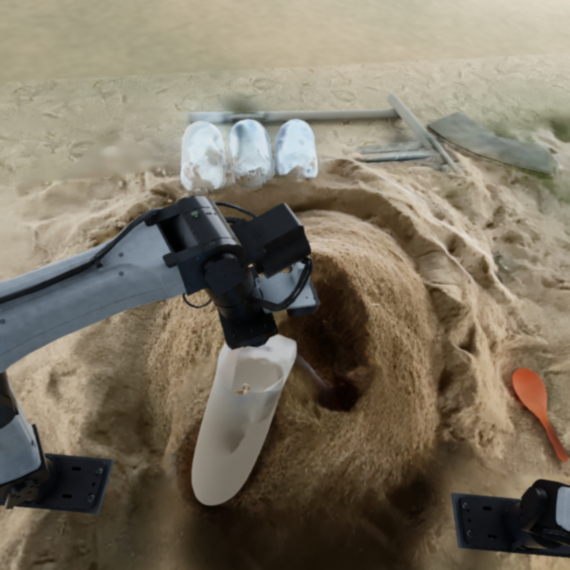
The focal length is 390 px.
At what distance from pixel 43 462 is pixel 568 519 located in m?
0.709

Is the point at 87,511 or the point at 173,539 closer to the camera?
the point at 87,511

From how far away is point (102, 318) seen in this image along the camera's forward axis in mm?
348

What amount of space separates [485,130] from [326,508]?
56.15 inches

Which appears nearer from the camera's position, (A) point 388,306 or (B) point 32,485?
(B) point 32,485

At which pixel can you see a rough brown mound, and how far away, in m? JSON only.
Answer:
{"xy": [395, 338], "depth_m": 0.816}

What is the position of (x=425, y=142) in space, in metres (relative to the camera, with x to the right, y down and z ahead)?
(0.494, -0.499, 1.366)

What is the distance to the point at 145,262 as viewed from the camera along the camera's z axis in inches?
12.90

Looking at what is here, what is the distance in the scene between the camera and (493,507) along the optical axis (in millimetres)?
660

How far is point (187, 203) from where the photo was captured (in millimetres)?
363

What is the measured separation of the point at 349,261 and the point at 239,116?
0.843 metres

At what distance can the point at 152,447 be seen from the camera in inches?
30.77

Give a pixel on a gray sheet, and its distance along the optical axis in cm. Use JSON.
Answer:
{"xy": [492, 144], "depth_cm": 143.6}

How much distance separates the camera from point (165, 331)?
860 mm

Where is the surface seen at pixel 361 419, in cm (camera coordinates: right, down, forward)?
(14.7, 25.8, 74.4)

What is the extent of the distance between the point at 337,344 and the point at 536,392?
20.42 inches

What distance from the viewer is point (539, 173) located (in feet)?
4.511

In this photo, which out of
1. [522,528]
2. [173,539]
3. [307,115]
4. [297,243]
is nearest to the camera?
[297,243]

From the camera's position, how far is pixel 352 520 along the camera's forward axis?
0.730 meters
